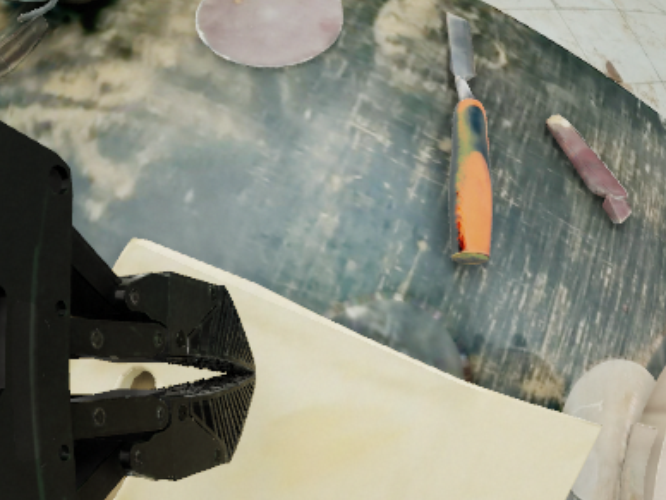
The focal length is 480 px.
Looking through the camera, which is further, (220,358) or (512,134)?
(512,134)

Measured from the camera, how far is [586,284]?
1.141 feet

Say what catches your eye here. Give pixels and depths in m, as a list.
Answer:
- pale pinkish sanding disc (304, 11): 0.386 m
- rolled sandpaper (575, 153): 0.367 m

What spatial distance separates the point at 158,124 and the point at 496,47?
0.987 ft

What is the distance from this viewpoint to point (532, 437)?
26.3 centimetres

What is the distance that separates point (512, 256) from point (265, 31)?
0.27 meters

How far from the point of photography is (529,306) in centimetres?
33.6

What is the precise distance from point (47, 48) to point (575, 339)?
1.677ft

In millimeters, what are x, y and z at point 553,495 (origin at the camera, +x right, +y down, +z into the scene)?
(139, 155, 254)

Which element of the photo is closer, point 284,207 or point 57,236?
point 57,236

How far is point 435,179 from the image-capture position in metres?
0.36

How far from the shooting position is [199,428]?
138 millimetres

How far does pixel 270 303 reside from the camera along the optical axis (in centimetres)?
27.0

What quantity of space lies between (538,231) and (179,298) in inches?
11.88

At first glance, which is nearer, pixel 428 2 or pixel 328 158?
pixel 328 158

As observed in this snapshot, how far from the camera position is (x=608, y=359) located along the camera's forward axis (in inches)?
13.08

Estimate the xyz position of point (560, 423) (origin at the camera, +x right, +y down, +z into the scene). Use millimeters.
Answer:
(145, 109, 268)

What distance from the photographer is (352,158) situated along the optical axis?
352mm
